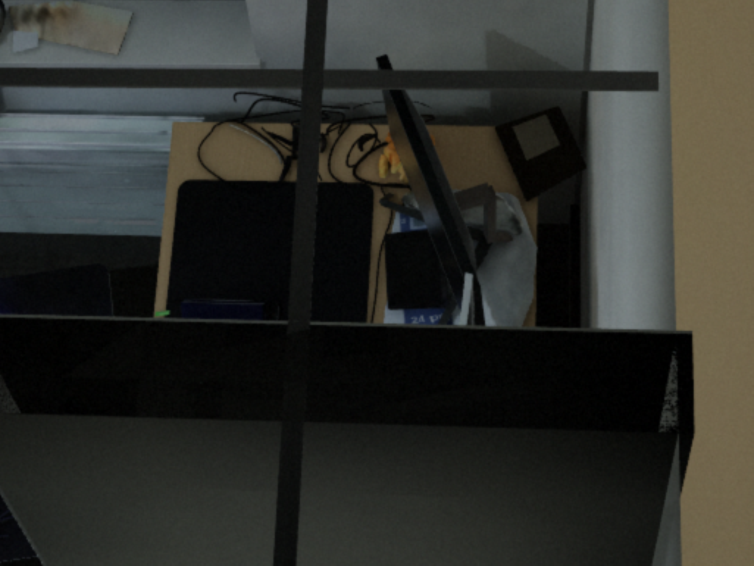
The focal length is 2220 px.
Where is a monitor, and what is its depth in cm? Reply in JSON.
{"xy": [410, 146], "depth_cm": 409.0}
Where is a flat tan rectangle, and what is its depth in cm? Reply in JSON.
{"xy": [63, 25], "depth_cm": 472.8}
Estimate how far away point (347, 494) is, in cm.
228.1
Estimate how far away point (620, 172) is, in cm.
322.8
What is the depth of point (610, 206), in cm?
355.4
